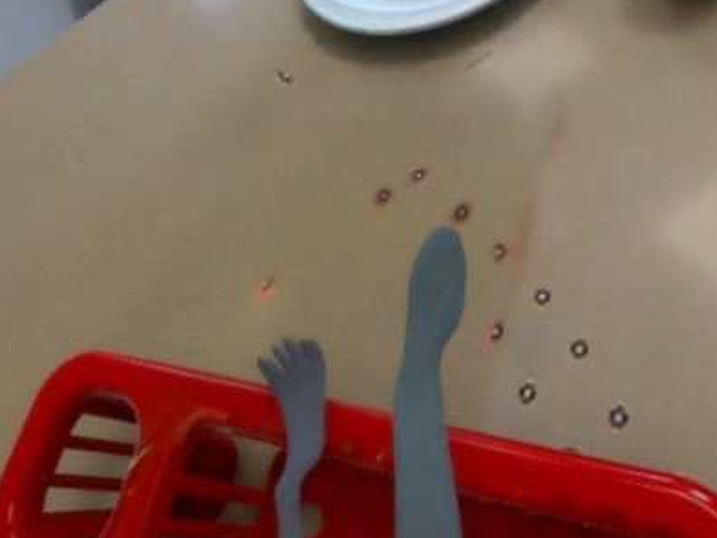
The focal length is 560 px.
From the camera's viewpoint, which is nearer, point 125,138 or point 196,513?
point 196,513

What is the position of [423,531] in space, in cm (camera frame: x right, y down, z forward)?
(1.6, 5.8, 13.1)

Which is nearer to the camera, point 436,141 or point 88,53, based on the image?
point 436,141

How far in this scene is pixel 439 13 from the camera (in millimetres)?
316

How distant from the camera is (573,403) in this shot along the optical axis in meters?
0.230

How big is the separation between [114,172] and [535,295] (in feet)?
0.988

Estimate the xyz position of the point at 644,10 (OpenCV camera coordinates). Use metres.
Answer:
(0.154, -0.139, 0.277)

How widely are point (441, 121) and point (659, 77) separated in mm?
113

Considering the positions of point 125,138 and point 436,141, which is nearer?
point 436,141

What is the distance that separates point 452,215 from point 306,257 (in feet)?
0.275

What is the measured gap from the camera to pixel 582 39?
0.287 meters

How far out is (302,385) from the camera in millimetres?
203

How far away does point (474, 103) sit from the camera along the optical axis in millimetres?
301

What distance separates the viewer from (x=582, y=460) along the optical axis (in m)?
0.165

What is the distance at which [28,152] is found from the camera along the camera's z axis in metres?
0.452

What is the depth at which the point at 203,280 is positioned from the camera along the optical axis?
33.4 cm

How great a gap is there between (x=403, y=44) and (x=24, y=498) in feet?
0.969
